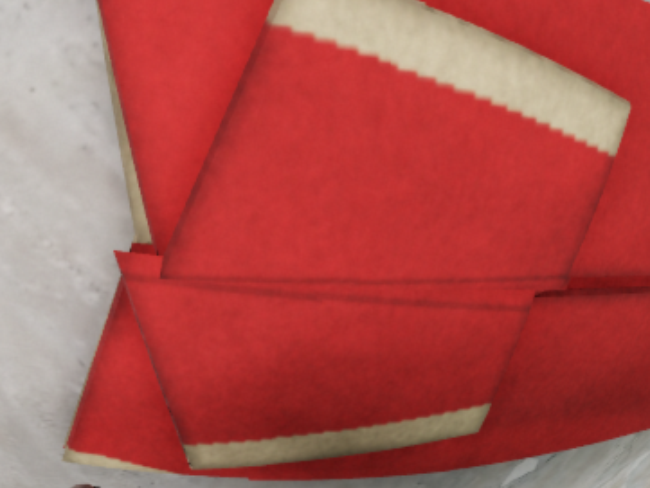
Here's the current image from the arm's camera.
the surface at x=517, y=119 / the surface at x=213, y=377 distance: 9.9 centimeters.
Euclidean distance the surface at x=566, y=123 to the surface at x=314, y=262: 7.2 centimeters.
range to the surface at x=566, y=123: 11.9 centimeters.
